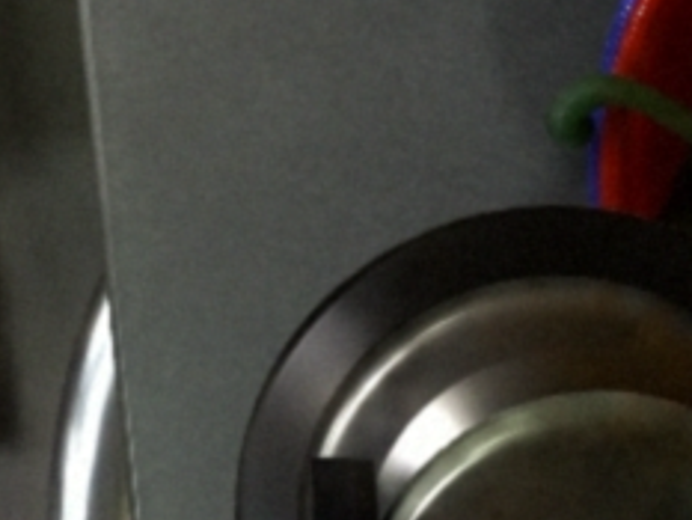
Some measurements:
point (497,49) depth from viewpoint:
0.270 m
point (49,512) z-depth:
0.391 m
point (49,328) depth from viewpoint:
1.195 m
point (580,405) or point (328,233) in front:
point (580,405)
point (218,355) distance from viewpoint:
0.288 m
